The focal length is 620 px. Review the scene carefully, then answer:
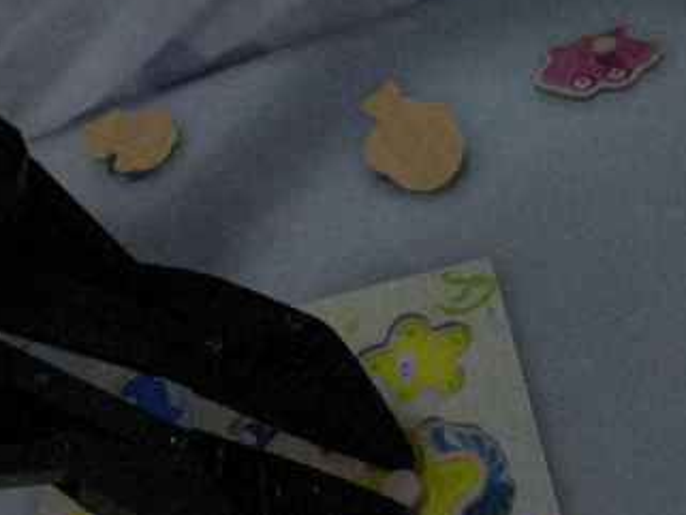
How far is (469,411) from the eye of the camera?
24.0cm

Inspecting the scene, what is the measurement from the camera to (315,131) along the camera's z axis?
0.405 metres

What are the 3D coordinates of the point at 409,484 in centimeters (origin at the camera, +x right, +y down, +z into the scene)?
(2.0, 7.0, 17.6)

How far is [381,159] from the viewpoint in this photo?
0.350 m

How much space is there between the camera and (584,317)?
261 millimetres

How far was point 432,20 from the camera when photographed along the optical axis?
1.457 feet

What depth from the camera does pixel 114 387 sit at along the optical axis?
1.002 ft

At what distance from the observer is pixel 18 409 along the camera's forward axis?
0.454ft

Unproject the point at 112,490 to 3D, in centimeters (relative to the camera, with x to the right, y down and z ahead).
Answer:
(-5.2, 5.3, 13.0)

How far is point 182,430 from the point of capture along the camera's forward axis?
14.4cm

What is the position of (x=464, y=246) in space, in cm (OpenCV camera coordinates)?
(5.9, -0.1, 30.6)

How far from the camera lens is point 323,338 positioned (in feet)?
0.593
